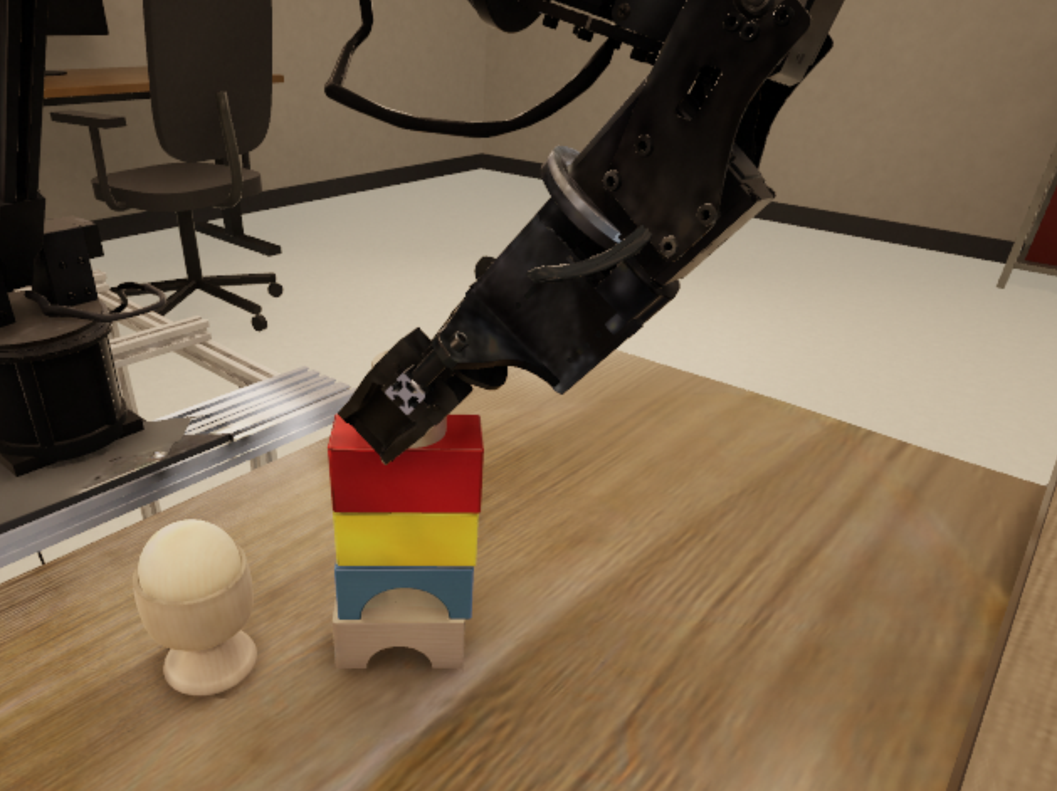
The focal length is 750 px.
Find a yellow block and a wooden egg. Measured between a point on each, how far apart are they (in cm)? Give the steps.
Yellow block: at (402, 546), depth ≈ 31.6 cm
Wooden egg: at (207, 561), depth ≈ 30.6 cm
Gap across the image ≈ 8.0 cm
Depth gap = 31.6 - 30.6 = 1.0 cm
Straight-line distance = sqrt(gap across the image^2 + depth gap^2) = sqrt(8.0^2 + 1.0^2) = 8.1 cm
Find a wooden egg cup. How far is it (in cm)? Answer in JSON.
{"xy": [197, 654], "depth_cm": 33.7}
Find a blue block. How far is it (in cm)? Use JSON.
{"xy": [373, 580], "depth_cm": 32.4}
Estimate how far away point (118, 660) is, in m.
0.353
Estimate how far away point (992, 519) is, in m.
0.462
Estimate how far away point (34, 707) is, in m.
0.329
